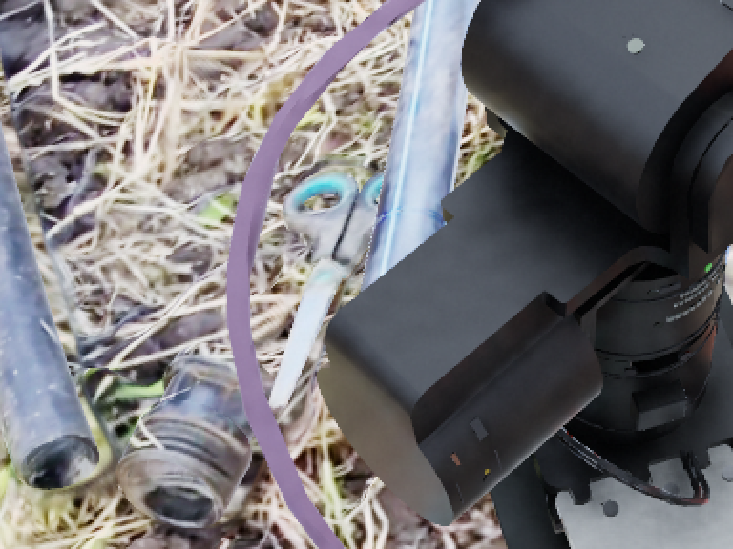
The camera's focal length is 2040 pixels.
### Tell me the distance from the camera to the scissors at (x=331, y=235). Answer in mm. Leave out the unit.
955

### Is the separation between the surface at (x=33, y=391) and the camera under 440 millimetres? Reply YES or NO.
NO

### Is the surface at (x=14, y=353) set back farther from the camera than the surface at (x=648, y=443)? Reply YES or NO.
YES

### Say whether the surface at (x=365, y=225) is located less than 680 millimetres from the camera that shot this. Reply YES or NO.
NO

### depth from camera for the dark threaded adaptor at (x=209, y=460)
Answer in mm. Leave out the unit.
842

